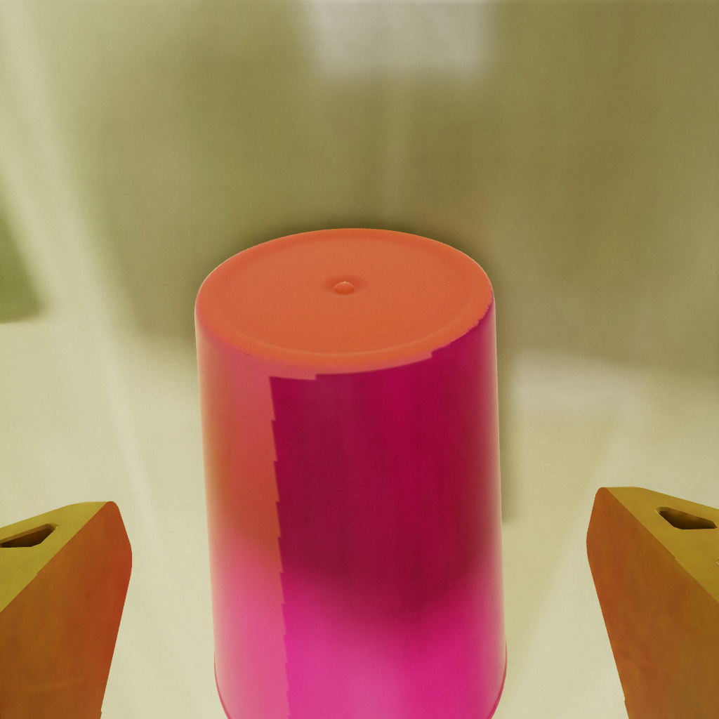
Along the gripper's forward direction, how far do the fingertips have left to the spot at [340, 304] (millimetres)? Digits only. 11
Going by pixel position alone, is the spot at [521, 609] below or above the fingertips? Below.
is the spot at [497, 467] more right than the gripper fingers Yes.
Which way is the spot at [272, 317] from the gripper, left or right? left
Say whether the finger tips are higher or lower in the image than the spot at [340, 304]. Lower.
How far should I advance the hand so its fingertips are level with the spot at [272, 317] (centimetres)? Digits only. 0.8
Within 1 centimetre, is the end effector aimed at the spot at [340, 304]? No.
